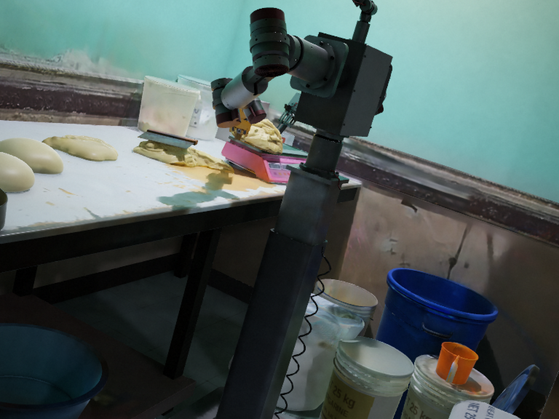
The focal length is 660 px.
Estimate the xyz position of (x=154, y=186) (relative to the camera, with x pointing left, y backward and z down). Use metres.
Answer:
(0.389, -2.057, -0.071)

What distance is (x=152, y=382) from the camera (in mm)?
2312

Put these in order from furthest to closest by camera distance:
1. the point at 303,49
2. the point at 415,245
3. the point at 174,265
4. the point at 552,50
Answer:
1. the point at 174,265
2. the point at 415,245
3. the point at 552,50
4. the point at 303,49

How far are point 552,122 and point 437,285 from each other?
35.50 inches

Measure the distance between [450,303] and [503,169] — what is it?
0.672 metres

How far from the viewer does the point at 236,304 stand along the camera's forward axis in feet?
11.917

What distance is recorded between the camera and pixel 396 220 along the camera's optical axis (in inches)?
128.70

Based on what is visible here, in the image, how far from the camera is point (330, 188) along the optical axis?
2.108 m

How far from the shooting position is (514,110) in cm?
298.2

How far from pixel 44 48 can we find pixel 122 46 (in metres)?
0.438

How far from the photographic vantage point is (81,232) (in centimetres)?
154.0

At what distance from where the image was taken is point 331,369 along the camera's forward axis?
265.1cm

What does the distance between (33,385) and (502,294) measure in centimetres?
206.4

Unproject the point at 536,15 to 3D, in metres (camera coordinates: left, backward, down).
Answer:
(-1.132, -2.912, -0.856)

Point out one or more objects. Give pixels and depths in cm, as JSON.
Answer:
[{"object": "whitish container", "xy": [169, 104], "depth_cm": 290.9}, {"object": "weighing scale", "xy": [260, 164], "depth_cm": 264.9}, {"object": "large rough dough mass", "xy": [151, 153], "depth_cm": 245.5}]

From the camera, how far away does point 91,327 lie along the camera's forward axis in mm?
2575

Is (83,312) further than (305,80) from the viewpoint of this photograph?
Yes

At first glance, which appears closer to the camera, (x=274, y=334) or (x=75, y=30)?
(x=274, y=334)
